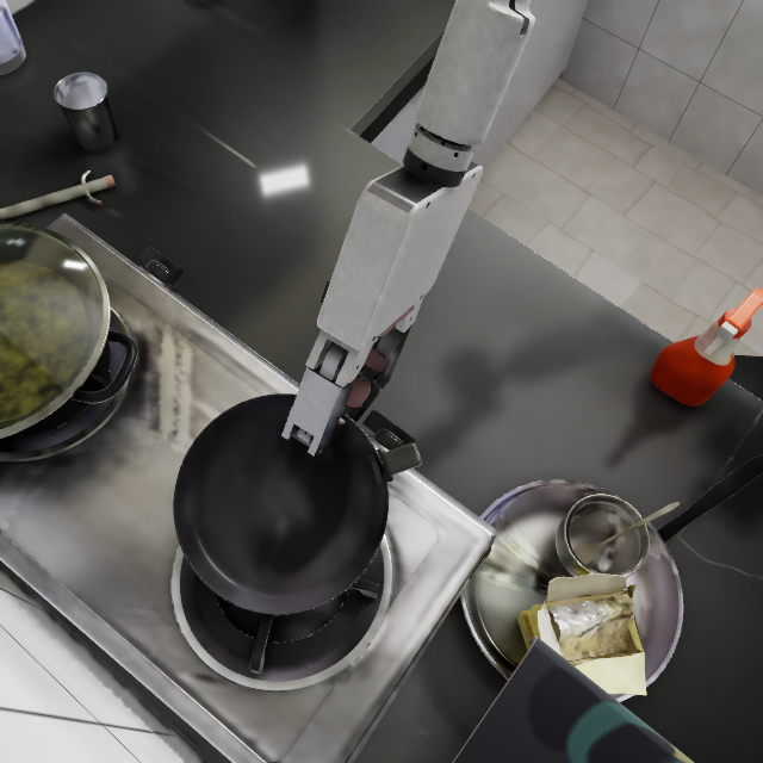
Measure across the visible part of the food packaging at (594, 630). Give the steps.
Physical span: about 5.7 cm
Opposite edges: (589, 601), (599, 656)
Span in pixels = sqrt((599 - 589)^2 + (656 - 601)^2) = 56 px
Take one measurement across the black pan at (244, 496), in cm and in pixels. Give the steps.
Physical span: about 20.0 cm
Opposite edges: (186, 455), (377, 551)
Span in pixels = sqrt((377 - 186)^2 + (551 - 455)^2) = 214 px
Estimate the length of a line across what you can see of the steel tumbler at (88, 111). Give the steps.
Physical span: about 6.7 cm
Opposite edges: (68, 122), (109, 101)
Span in pixels = sqrt((109 - 68)^2 + (122 - 101)^2) = 46 px
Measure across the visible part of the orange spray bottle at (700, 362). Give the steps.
Physical span: about 7.7 cm
Opposite edges: (673, 342), (725, 381)
Span in pixels = sqrt((725 - 673)^2 + (381 - 342)^2) = 65 px
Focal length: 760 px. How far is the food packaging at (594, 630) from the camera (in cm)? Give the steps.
Distance from the camera = focal length * physical span / span in pixels = 760 * 5.7 / 56 = 77.4 cm
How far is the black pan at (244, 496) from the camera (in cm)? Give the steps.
Distance from the camera = focal length * physical span / span in pixels = 760 * 20.0 / 214 = 71.0 cm
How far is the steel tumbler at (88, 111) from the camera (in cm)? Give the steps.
Distance from the camera = focal length * physical span / span in pixels = 760 * 6.7 / 46 = 110.7 cm
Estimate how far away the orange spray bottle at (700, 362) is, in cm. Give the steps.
Distance from the camera = focal length * physical span / span in pixels = 760 * 7.7 / 65 = 90.0 cm
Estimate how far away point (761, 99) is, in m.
2.05
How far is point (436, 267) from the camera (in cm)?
67.0
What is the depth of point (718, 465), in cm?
97.5
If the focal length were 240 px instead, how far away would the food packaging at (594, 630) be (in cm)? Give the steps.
Distance from the camera = focal length * physical span / span in pixels = 240 * 5.7 / 56 = 24.4 cm
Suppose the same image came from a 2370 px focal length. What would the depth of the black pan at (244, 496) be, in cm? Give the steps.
Distance from the camera = focal length * physical span / span in pixels = 2370 * 20.0 / 214 = 221.5 cm
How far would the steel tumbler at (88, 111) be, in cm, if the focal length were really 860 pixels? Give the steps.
Distance from the camera = focal length * physical span / span in pixels = 860 * 6.7 / 46 = 125.3 cm
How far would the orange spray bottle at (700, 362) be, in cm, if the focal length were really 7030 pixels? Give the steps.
Distance from the camera = focal length * physical span / span in pixels = 7030 * 7.7 / 65 = 832.8 cm
